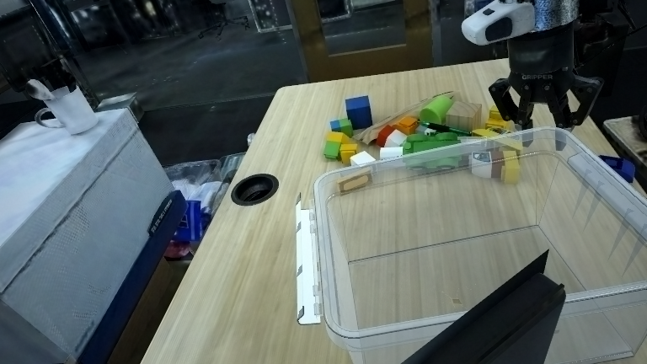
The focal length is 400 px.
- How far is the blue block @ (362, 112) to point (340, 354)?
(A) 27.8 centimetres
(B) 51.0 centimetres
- B
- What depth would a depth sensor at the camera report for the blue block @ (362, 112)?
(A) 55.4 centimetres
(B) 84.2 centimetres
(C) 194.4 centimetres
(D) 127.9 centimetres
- B
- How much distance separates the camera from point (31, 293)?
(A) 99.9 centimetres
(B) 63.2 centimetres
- B
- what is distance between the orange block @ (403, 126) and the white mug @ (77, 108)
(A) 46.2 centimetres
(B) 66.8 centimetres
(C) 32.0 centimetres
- B
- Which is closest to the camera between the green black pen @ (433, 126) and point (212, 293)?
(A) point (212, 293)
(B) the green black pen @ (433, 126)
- A
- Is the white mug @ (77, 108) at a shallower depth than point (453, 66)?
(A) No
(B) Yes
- B
